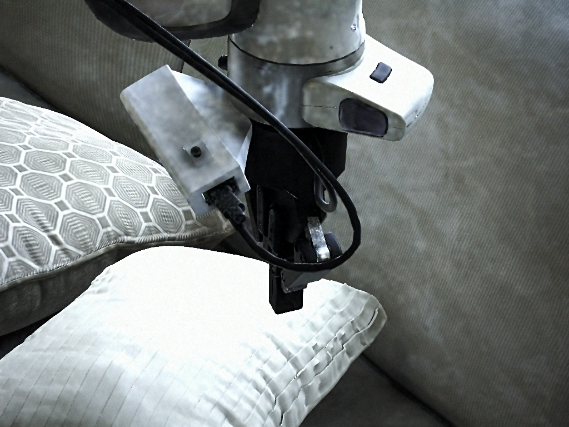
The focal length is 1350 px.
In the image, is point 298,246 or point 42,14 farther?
point 42,14

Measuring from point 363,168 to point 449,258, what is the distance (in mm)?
161

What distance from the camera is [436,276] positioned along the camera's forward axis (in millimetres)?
1273

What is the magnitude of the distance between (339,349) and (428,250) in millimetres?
145

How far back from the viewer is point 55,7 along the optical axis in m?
1.96

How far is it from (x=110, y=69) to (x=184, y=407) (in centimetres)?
89.8

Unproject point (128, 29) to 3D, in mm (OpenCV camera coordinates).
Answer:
(-94, -110, 807)

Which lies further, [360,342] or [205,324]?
[360,342]

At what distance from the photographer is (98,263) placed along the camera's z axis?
4.545 ft

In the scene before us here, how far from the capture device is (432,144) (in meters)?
1.29

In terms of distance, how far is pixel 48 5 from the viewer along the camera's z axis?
77.88 inches

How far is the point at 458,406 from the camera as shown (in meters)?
1.25

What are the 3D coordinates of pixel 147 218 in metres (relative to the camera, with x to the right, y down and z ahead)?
(-0.145, 0.006, 1.432)

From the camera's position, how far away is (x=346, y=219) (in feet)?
4.58

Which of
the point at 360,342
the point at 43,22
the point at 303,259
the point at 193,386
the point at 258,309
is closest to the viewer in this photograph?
the point at 303,259

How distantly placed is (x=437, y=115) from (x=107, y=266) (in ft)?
1.24

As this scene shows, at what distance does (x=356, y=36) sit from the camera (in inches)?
33.13

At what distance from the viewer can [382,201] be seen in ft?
4.42

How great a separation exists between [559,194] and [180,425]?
388 mm

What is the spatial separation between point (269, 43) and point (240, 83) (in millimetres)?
41

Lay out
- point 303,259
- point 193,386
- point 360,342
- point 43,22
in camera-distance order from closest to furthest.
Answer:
point 303,259 < point 193,386 < point 360,342 < point 43,22

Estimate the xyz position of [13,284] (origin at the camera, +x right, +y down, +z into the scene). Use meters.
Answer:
(-0.258, 0.067, 1.284)

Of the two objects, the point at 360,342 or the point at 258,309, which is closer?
the point at 258,309
